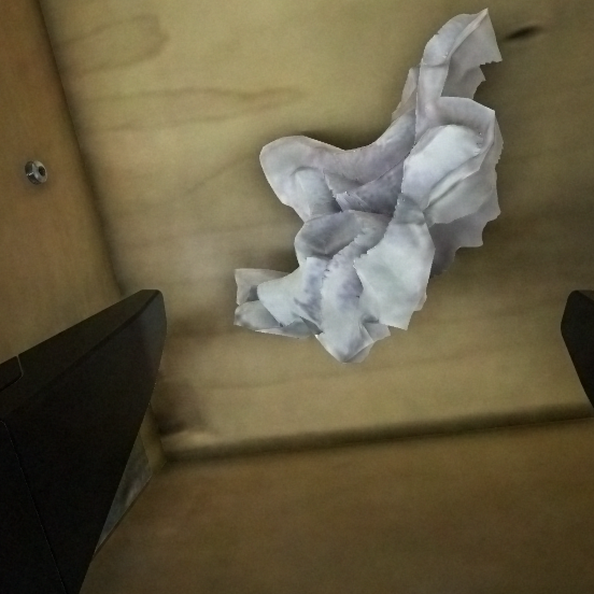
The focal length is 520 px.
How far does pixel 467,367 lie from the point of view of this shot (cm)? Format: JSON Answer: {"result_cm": 18.4}
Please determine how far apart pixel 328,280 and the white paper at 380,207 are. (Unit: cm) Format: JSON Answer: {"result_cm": 2.6}
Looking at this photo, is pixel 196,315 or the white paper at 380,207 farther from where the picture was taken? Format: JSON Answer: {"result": "pixel 196,315"}
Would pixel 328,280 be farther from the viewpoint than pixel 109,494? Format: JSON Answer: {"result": true}
